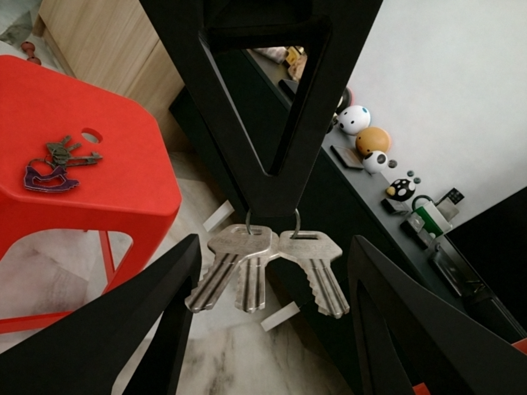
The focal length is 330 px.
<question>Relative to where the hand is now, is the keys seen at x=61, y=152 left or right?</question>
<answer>left</answer>
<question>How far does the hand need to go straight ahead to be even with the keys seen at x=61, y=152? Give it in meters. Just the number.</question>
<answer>0.297</answer>
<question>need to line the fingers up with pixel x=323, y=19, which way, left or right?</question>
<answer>right</answer>
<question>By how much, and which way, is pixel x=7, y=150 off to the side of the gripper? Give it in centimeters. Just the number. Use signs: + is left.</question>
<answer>32.9</answer>
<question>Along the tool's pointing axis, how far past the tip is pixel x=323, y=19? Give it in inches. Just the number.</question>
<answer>0.6</answer>
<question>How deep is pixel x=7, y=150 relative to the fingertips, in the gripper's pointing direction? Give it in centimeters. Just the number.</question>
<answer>25.7</answer>
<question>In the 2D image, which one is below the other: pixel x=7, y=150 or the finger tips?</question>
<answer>the finger tips</answer>
